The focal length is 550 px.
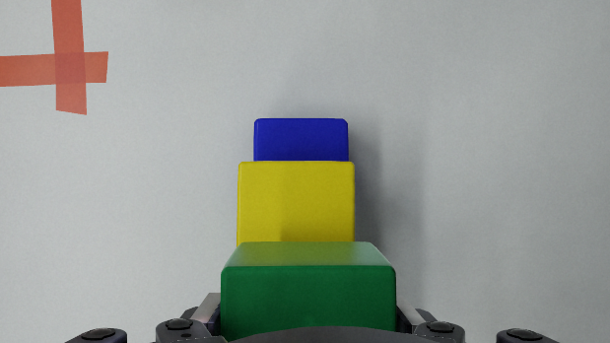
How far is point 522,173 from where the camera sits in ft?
1.090

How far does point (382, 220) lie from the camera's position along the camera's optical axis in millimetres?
331

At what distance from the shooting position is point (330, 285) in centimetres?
15.3

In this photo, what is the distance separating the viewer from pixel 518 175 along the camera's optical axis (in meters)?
0.332

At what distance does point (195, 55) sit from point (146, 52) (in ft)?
0.096

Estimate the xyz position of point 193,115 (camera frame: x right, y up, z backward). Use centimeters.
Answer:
(-6.6, 3.3, -32.7)

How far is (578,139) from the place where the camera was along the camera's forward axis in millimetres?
333

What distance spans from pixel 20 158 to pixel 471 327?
0.288 m

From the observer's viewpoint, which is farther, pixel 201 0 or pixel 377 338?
pixel 201 0

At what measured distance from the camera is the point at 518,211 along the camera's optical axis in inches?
13.10

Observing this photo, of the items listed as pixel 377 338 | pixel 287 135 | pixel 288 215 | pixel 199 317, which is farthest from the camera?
pixel 287 135

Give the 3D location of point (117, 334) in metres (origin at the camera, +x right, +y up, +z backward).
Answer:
(-0.046, -0.040, -0.134)

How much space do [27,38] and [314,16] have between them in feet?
0.563

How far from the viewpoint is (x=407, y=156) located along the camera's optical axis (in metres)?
0.331

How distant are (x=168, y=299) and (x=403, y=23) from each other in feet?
0.711

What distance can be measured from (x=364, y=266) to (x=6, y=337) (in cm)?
27.1

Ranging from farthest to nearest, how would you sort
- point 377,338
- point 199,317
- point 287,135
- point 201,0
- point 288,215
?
1. point 201,0
2. point 287,135
3. point 288,215
4. point 199,317
5. point 377,338

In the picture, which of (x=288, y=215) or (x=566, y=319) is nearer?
(x=288, y=215)

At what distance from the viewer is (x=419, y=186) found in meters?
0.331

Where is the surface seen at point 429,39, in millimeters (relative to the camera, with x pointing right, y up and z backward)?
(74, 78, -330)

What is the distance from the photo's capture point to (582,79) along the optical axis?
1.090 feet

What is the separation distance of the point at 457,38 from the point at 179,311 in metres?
0.233

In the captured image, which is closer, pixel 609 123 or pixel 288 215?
pixel 288 215
